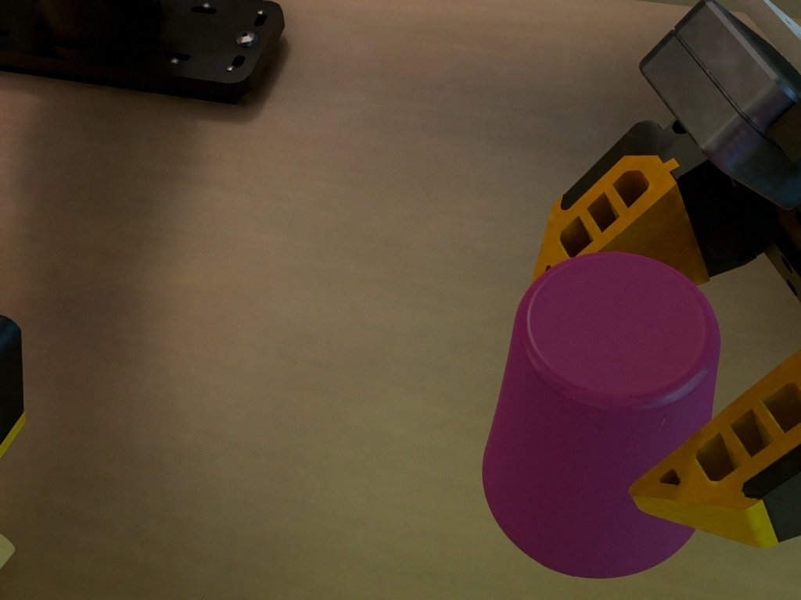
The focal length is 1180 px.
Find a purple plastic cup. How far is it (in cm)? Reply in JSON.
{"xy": [634, 333], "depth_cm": 32.3}
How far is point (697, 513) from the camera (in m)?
0.32
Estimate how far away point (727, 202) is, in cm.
36.0
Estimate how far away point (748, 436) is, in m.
0.32
